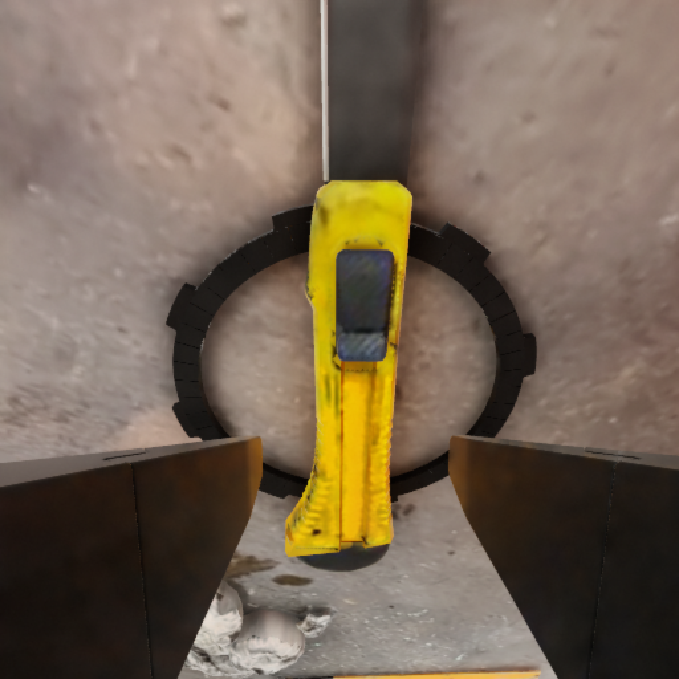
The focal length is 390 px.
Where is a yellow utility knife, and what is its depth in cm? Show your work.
Position in the image: (368, 345)
Edges: (305, 282), (404, 287)
Size in the image = √((404 − 305)² + (287 − 282)²) = 99 px
Real size ≈ 2.5 cm
Depth = focal length × real size ÷ size in the image = 390 × 2.5 ÷ 99 = 9.8 cm
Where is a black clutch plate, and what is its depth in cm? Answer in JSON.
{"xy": [183, 312], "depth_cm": 11.4}
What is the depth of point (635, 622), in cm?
4.4
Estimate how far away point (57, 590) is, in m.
0.04
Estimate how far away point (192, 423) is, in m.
0.14
